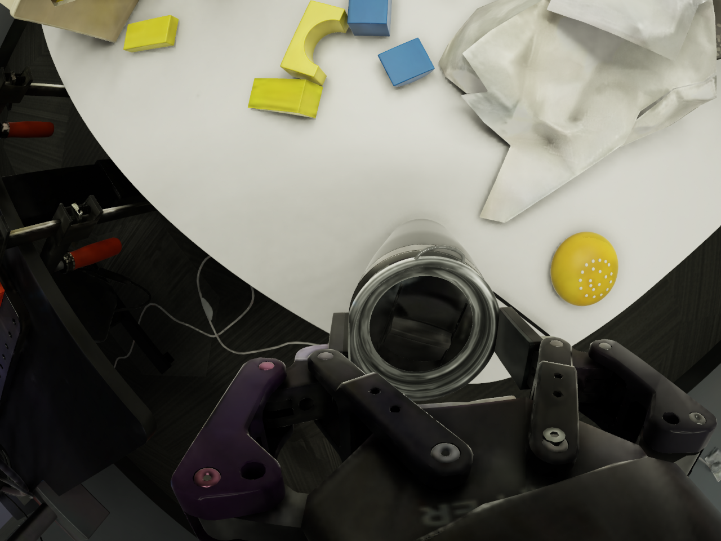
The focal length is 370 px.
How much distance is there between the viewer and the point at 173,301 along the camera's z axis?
4.057 feet

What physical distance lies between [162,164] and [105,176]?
23.1 cm

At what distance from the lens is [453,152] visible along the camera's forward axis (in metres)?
0.278

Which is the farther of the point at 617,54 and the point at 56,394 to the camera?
the point at 56,394

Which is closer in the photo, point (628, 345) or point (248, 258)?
point (248, 258)

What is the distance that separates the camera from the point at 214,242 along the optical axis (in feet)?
1.091

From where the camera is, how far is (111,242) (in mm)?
371

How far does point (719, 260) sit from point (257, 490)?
1.526m

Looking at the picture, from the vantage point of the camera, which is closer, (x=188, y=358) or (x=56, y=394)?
(x=56, y=394)

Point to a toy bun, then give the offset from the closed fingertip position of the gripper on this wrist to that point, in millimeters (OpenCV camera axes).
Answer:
[574,262], offset (144, -32, 96)

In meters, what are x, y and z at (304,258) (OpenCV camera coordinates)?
(-0.049, -0.011, 0.322)

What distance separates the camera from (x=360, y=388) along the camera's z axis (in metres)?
0.091

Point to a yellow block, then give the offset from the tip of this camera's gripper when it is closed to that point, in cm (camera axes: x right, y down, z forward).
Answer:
[299, 93], offset (-7.5, -16.1, 9.0)

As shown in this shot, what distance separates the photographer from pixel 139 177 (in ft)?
1.072

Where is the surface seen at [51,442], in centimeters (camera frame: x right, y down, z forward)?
(-35.7, 19.8, 28.9)

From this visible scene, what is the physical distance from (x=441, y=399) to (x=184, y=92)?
1154 millimetres

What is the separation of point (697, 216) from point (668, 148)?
75mm

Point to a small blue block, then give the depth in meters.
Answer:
[405, 67], 0.249 meters

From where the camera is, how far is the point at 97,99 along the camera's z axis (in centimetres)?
31.0

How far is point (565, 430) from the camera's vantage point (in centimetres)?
7.0

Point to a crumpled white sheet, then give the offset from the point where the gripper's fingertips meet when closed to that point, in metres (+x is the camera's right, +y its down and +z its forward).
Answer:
[548, 108], offset (0.105, -0.140, 0.052)
